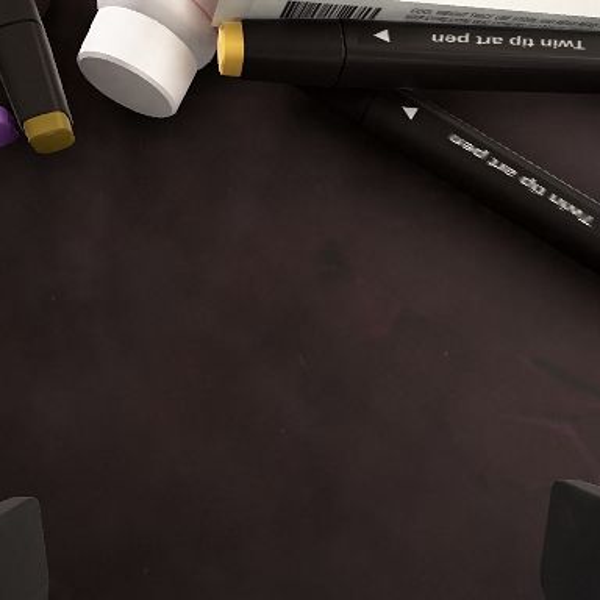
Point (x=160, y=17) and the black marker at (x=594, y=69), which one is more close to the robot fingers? point (x=160, y=17)
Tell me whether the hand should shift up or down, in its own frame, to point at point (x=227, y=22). up
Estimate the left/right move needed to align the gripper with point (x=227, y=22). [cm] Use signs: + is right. -1.4
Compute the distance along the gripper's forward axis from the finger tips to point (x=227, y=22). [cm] 10.1
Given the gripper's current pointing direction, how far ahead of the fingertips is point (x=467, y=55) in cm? 10.7
